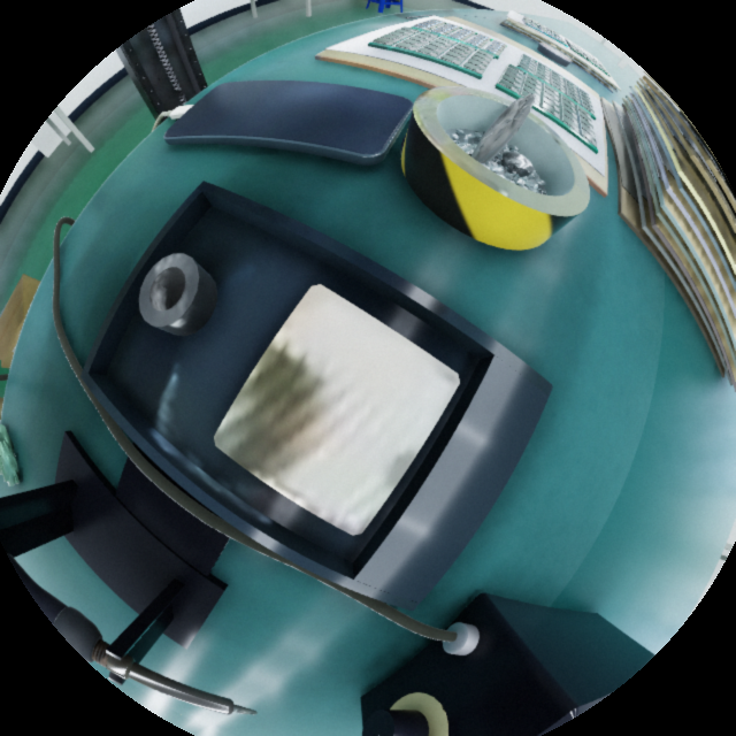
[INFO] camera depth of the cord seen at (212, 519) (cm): 8.6
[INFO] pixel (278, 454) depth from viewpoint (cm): 7.6
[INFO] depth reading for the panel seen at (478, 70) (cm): 12.7
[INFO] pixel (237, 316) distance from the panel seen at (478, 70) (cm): 27.7
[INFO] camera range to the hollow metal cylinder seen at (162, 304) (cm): 9.0
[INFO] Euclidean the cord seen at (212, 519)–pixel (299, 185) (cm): 15.1
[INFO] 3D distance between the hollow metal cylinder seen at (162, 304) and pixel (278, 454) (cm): 7.8
